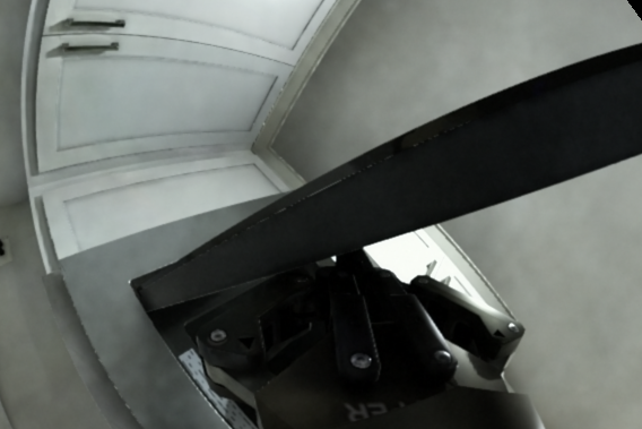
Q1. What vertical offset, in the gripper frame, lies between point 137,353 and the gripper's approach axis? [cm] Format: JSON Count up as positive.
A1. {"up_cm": -12.5}

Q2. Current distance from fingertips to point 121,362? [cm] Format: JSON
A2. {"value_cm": 24.7}

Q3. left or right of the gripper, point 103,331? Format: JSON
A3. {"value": "left"}

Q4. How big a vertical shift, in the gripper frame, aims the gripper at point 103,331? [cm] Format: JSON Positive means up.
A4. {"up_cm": -10.1}

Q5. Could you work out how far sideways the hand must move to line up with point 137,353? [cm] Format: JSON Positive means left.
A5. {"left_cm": 20.1}

